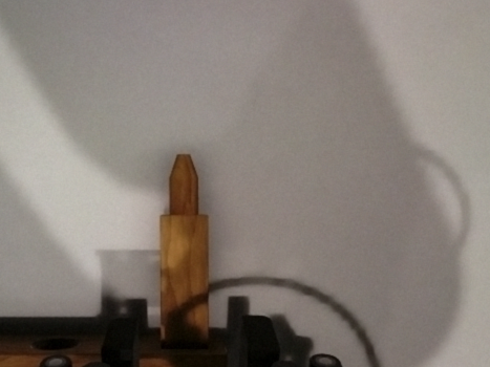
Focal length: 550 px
The point at [220, 164] is located 68 mm from the end effector's fingertips.
Along its own axes, the gripper should go toward the point at [251, 0] by 21 mm right and 96 mm up.
The fingertips would draw level with the point at [251, 0] after a forward move of 59 mm.
